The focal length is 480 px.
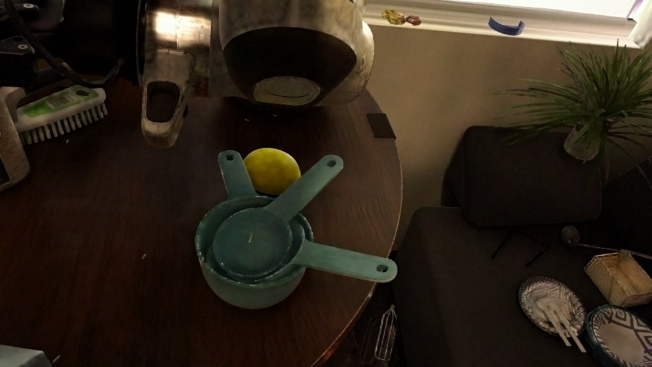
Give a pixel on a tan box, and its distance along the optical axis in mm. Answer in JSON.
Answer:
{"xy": [614, 279], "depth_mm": 1288}

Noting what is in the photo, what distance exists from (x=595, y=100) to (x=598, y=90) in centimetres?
8.1

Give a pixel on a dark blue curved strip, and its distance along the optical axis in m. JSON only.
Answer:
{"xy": [513, 28], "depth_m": 1.359}

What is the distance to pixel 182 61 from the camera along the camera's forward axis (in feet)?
1.147

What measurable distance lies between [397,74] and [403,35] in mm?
124

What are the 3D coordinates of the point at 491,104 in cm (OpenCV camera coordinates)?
(53.4, -25.3, 153.5)

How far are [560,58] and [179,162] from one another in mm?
1324

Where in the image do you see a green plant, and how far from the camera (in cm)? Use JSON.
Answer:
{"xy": [619, 105], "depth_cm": 126.5}

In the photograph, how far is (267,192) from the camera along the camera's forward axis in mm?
473

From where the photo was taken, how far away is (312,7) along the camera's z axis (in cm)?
27.7

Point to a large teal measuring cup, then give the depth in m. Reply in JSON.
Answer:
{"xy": [265, 293], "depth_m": 0.351}

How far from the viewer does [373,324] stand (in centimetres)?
162.3

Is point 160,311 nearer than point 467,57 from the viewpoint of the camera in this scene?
Yes

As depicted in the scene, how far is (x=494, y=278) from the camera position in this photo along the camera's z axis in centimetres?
131.5

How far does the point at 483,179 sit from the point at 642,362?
60.2 cm

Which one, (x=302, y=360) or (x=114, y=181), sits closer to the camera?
(x=302, y=360)

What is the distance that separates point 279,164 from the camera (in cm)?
46.1

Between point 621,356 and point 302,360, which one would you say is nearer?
point 302,360

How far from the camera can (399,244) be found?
2001 mm

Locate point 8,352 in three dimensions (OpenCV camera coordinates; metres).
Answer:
(-0.187, 0.099, 0.281)

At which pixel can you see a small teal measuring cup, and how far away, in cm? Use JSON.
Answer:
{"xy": [248, 231], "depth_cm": 40.7}

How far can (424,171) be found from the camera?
1.712m
